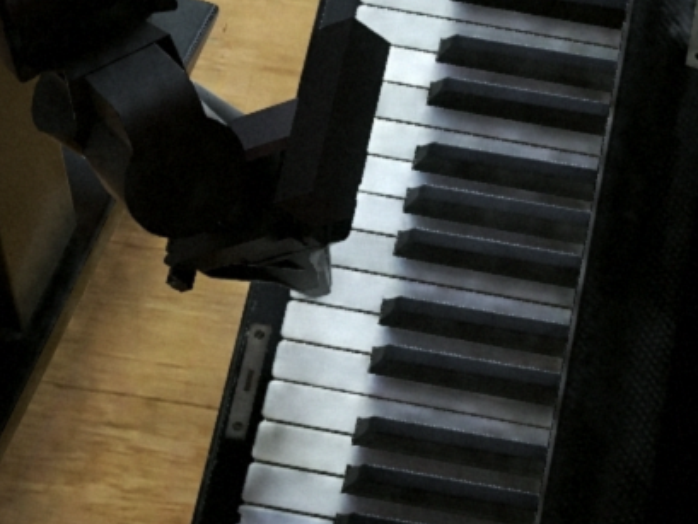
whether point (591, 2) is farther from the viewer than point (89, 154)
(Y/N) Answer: Y
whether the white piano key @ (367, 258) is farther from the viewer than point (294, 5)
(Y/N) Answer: N
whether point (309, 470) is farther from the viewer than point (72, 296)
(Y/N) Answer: N
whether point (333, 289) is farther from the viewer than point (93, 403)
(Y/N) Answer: N
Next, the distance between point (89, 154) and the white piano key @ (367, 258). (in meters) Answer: The white piano key @ (367, 258) lies at a distance from point (89, 154) of about 0.26 metres.
